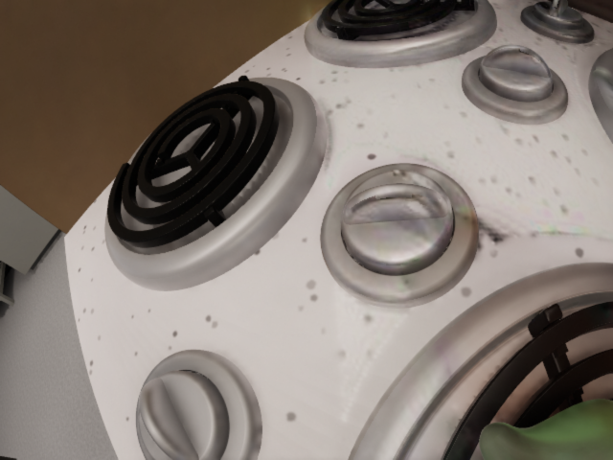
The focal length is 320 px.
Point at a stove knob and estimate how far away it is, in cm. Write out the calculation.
Location: (391, 227)
Edge pixels: (340, 222), (453, 222)
Span in pixels = 453 - 340 = 113 px
True span ≈ 3.5 cm
Distance from the camera = focal length * true span / span in pixels = 320 * 3.5 / 113 = 9.9 cm
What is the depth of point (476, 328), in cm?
6.9
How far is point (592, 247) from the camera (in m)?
0.073
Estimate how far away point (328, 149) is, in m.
0.136
